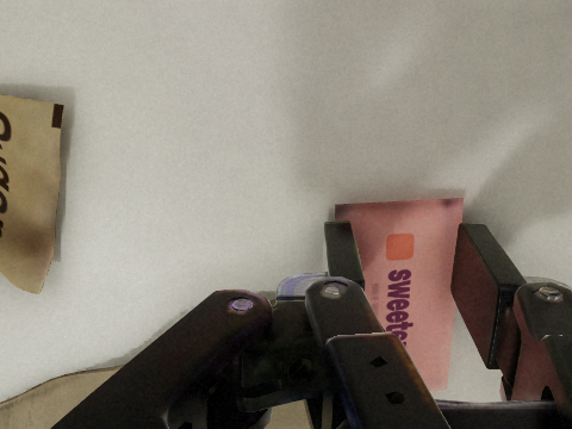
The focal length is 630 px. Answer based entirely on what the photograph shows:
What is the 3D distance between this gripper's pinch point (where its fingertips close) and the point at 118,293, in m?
0.080

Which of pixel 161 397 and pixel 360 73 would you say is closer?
pixel 161 397

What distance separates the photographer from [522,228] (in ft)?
0.560

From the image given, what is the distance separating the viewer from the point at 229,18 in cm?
15.1

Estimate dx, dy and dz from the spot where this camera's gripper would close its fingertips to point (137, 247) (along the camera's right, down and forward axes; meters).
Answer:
(-0.072, -0.002, 0.001)

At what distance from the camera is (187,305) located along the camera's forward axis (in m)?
0.180

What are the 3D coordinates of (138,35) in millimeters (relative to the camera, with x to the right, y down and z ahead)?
(-36, -43, 152)

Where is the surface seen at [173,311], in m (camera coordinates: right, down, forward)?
(-0.032, 0.028, 0.180)

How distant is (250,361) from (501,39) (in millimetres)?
98

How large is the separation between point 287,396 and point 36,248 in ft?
0.278

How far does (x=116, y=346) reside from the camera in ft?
0.606

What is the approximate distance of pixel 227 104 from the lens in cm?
15.8

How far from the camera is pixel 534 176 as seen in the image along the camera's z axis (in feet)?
0.542

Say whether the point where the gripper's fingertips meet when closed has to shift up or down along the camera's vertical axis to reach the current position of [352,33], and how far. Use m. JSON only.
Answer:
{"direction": "up", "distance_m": 0.055}

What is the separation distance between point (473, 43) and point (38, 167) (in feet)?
0.371

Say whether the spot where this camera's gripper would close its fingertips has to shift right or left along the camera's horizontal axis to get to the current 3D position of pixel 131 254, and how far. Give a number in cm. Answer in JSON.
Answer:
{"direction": "left", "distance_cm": 7.4}

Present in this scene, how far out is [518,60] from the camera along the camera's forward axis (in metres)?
0.154

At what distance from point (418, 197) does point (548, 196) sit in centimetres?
3.5

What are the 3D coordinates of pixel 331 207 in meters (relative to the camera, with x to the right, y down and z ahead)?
(0.012, -0.002, 0.169)

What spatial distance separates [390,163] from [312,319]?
61 millimetres

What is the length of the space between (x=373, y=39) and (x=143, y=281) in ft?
0.296

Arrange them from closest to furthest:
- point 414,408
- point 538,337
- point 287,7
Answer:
point 414,408
point 538,337
point 287,7

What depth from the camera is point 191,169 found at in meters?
0.165

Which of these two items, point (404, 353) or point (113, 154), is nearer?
point (404, 353)

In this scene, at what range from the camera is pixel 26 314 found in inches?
7.12

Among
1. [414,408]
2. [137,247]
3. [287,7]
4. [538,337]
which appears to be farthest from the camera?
[137,247]
